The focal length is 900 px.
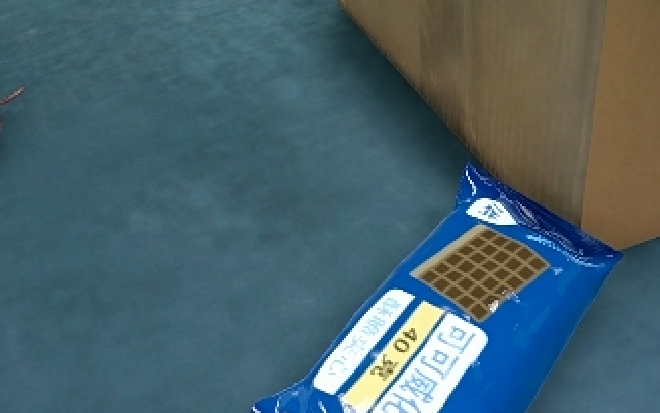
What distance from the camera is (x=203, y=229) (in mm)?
342

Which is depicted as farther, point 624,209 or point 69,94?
point 69,94

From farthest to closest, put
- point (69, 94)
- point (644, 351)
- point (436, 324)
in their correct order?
point (69, 94) > point (644, 351) > point (436, 324)

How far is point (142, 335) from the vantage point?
0.988ft

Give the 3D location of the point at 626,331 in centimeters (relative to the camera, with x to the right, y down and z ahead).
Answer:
(9.1, 3.9, 28.1)

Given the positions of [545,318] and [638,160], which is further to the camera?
[638,160]

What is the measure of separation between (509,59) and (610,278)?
8.0cm

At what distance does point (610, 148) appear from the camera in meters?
0.28

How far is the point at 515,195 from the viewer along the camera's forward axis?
0.29 metres

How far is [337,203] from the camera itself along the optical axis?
1.136 feet

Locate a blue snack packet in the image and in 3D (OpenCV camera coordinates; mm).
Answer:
[503, 256], at (51, 15, 269)

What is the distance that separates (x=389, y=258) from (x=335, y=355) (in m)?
0.08

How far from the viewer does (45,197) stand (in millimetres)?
370

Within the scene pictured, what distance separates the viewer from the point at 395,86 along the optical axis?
16.09 inches

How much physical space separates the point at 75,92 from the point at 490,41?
21.4 centimetres

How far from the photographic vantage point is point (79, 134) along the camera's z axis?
40.5 centimetres

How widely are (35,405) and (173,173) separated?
124mm

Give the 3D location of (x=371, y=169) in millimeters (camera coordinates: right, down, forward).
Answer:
(16, -15, 361)
